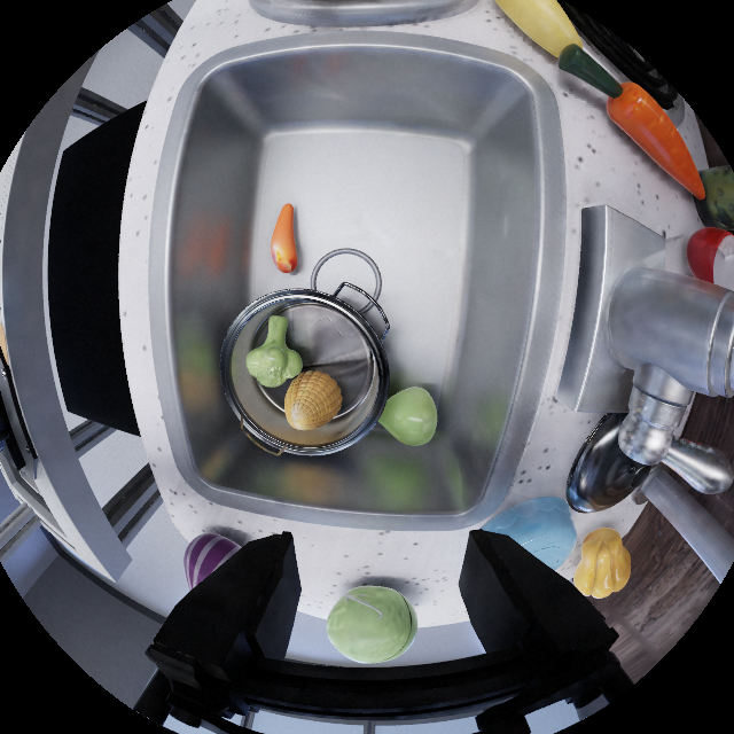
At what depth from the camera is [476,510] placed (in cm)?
13.5

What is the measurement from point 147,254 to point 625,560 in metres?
0.364

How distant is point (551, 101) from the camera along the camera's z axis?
72mm

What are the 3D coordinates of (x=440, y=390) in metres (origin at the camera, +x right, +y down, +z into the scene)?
(0.050, 0.016, 0.188)

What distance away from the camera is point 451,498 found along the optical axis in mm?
147

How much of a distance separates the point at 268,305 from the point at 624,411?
19.4cm

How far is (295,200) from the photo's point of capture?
0.155 metres

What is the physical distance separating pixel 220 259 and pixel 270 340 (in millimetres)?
56

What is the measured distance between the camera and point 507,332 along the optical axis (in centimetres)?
12.2

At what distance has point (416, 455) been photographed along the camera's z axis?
0.592ft

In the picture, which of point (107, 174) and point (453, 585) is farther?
point (107, 174)

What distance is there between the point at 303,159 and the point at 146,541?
1.845 m

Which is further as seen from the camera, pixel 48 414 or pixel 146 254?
pixel 48 414

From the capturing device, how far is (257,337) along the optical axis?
0.587 feet

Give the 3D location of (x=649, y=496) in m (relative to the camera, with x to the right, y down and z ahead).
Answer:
(0.216, 0.098, 0.125)

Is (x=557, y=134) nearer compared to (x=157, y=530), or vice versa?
(x=557, y=134)

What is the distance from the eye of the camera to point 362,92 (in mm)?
105
